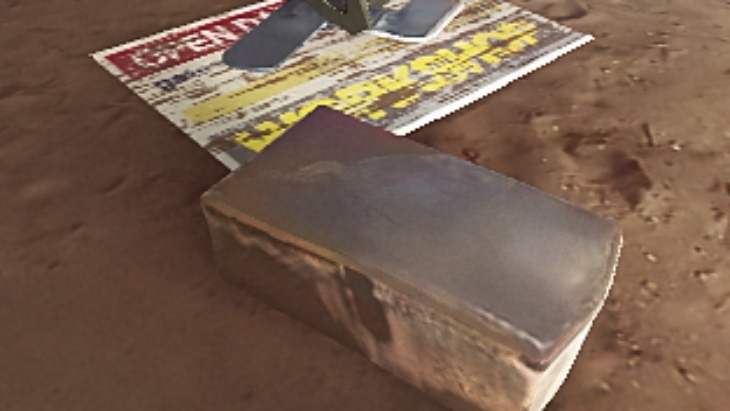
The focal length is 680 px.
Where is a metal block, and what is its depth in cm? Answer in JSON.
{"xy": [474, 276], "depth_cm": 37.4}
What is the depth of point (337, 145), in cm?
46.0
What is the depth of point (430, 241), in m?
0.393
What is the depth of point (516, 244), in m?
0.396
